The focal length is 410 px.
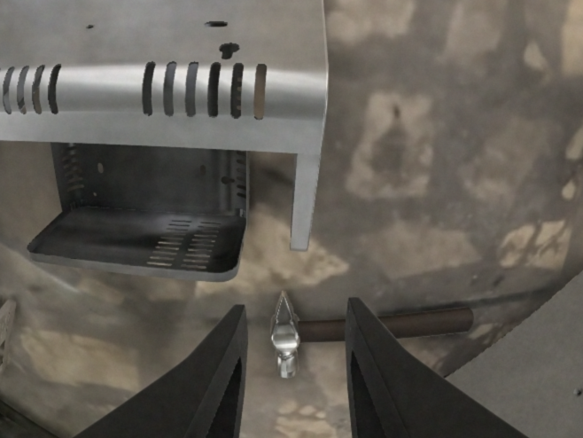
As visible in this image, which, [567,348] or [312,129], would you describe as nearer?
[312,129]

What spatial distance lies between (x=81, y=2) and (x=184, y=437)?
21.2 cm

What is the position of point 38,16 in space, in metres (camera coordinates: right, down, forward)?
(-0.132, -0.102, 0.169)

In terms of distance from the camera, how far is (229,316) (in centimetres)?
10.3

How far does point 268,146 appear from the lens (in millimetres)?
153

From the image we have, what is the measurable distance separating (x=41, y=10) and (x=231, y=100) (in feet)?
0.620

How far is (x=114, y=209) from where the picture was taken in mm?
391

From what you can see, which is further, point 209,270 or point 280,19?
point 209,270

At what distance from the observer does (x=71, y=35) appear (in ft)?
0.502

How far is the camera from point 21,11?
0.174 meters

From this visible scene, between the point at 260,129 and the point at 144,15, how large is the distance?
0.083 metres

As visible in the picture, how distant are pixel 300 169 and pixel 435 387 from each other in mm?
113

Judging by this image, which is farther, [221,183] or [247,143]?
[221,183]

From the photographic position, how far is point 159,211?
0.394m

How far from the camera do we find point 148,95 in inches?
13.40

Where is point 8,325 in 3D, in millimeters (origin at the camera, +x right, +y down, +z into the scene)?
(-387, 158, 468)

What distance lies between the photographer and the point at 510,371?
0.360 meters

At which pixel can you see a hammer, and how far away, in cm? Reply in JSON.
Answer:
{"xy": [283, 324], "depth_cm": 42.4}
